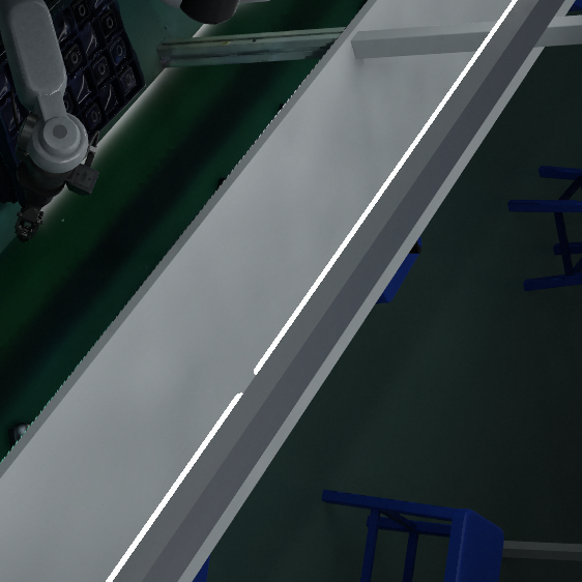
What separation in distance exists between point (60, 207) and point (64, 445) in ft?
2.81

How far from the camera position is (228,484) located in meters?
2.82

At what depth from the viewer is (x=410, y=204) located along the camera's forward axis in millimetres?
3264

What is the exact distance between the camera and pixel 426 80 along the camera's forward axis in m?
4.78

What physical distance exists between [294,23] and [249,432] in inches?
96.26

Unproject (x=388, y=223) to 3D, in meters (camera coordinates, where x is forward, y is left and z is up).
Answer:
(3.205, -0.132, 0.092)

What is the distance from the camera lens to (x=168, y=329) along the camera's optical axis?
3.90 m

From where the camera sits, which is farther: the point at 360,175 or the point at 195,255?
the point at 360,175

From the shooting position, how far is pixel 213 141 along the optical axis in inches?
192.18

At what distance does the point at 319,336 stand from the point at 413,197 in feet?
1.10

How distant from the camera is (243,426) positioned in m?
2.87

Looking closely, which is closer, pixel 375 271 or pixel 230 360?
pixel 375 271

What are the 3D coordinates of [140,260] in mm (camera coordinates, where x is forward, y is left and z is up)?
(4629, 295, 60)

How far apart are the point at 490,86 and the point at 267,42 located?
112.8 centimetres

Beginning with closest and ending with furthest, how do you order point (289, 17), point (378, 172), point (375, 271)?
point (375, 271) < point (378, 172) < point (289, 17)

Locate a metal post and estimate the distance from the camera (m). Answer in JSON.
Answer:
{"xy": [222, 51], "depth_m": 4.621}

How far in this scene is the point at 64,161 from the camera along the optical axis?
362.9 cm

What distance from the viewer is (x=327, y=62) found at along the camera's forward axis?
440.5 centimetres
